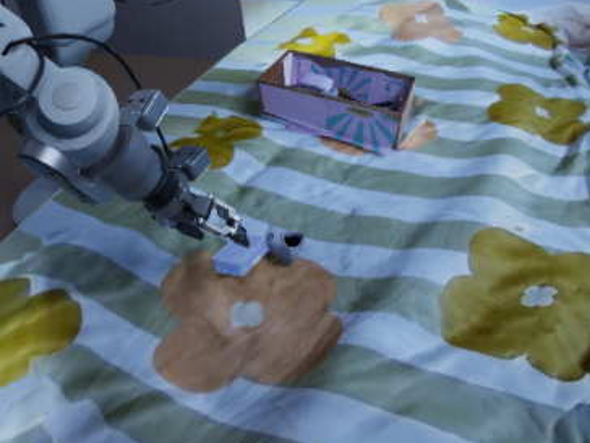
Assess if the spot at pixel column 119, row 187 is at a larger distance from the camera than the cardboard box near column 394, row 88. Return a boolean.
False
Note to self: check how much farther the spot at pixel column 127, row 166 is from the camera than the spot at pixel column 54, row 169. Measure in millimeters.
65
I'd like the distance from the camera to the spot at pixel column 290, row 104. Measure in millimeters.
861
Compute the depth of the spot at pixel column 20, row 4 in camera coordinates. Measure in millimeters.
686
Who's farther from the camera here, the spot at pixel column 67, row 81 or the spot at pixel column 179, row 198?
spot at pixel column 179, row 198
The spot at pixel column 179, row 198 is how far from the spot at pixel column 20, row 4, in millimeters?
695
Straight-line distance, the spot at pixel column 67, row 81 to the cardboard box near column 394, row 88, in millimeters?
763
